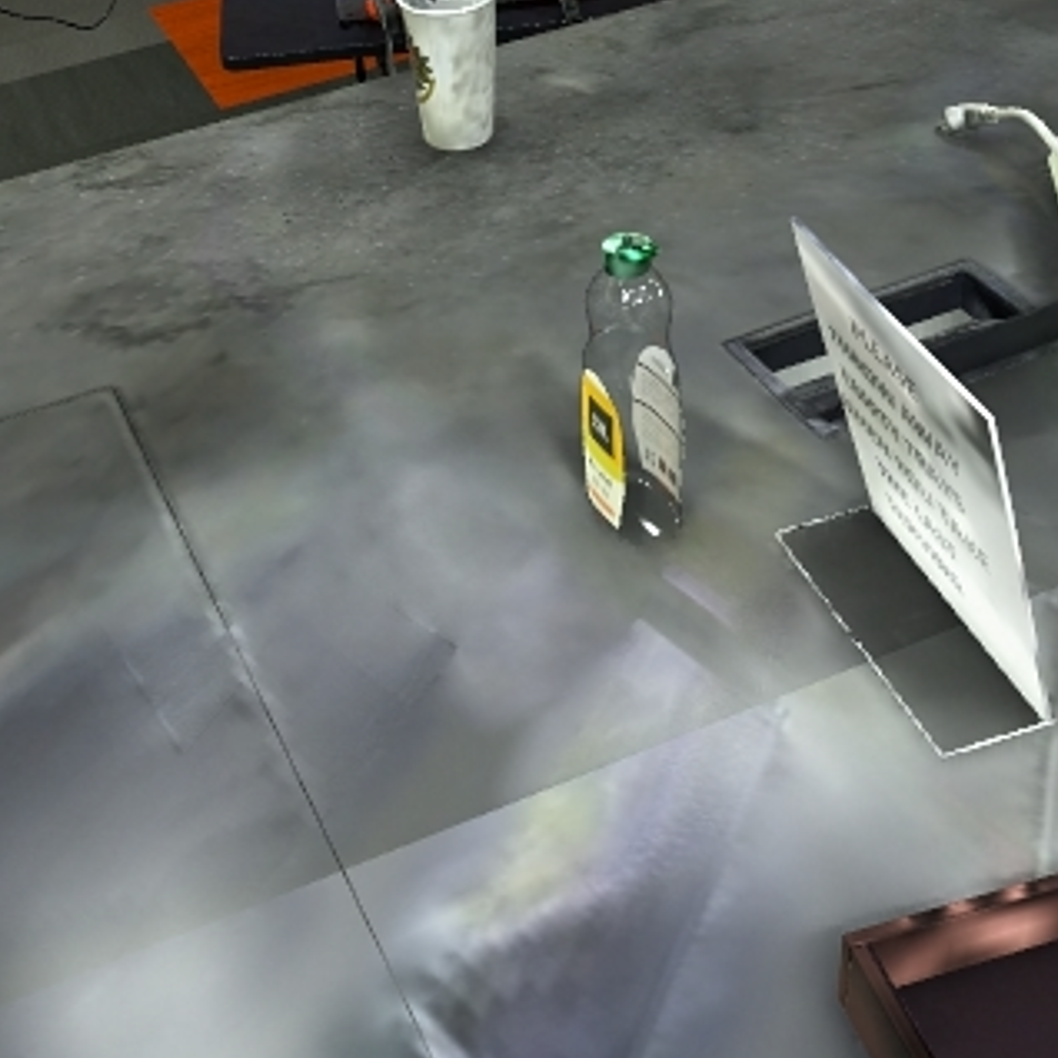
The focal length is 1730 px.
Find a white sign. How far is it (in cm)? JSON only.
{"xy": [936, 637], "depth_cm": 106.6}
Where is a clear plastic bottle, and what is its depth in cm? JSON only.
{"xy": [623, 394], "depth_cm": 109.1}
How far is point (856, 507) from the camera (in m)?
1.17
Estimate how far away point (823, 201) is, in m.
1.48
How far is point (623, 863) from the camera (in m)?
0.96
